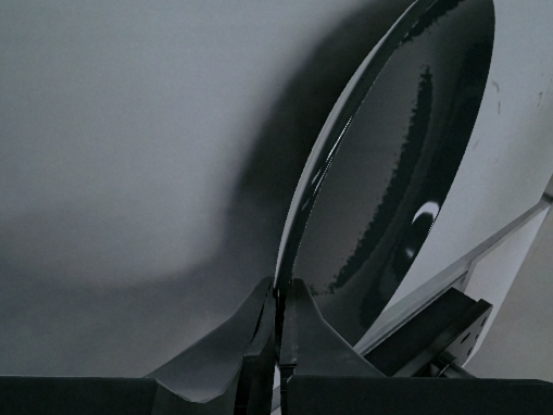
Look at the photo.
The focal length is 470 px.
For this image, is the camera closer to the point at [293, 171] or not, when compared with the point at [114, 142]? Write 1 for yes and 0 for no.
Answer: 0
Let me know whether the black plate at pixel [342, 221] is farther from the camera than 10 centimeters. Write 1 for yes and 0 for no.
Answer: 1
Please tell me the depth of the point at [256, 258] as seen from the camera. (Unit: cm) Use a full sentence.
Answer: From where the picture was taken, the point at [256, 258] is about 17.2 centimeters away.
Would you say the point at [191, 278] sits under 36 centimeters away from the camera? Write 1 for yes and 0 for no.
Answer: 1
